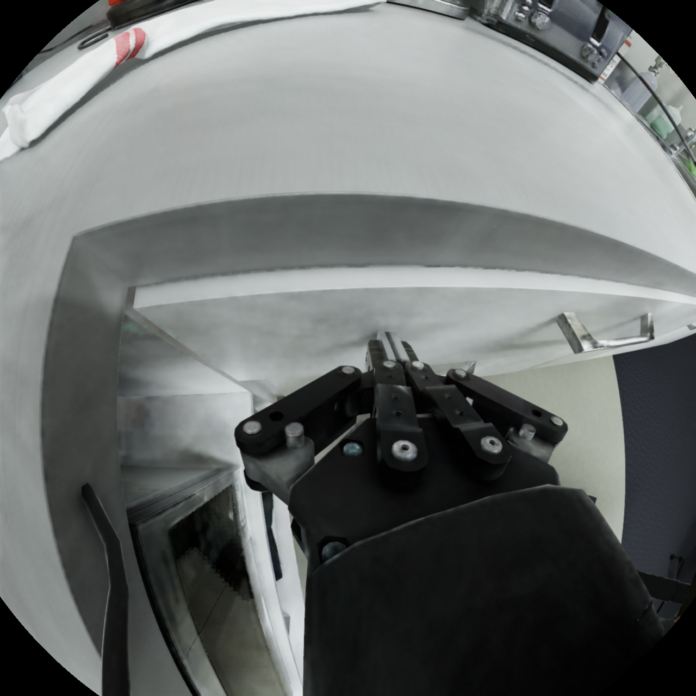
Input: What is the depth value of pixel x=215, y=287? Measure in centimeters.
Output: 10.1 cm, roughly.
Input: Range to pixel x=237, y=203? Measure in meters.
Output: 0.067 m or so.
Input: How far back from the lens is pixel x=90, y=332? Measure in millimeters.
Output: Approximately 70 mm.
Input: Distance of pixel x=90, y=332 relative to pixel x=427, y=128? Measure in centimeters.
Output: I get 13.5 cm.
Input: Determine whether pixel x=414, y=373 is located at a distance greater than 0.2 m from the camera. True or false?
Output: False.
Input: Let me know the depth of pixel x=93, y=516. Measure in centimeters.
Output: Close to 5.0 cm.
